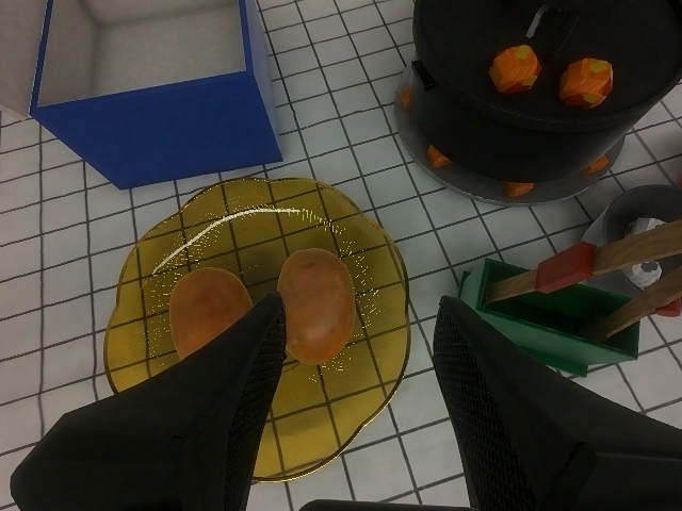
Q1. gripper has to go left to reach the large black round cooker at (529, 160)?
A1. nope

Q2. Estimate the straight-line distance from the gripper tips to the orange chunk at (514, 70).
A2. 23.8 centimetres

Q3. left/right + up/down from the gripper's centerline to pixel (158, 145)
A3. left by 18.7 centimetres and up by 1.8 centimetres

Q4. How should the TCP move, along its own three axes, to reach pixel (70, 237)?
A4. left by 29.4 centimetres, down by 7.3 centimetres and forward by 22.7 centimetres

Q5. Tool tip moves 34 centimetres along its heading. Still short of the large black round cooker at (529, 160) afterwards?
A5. nope

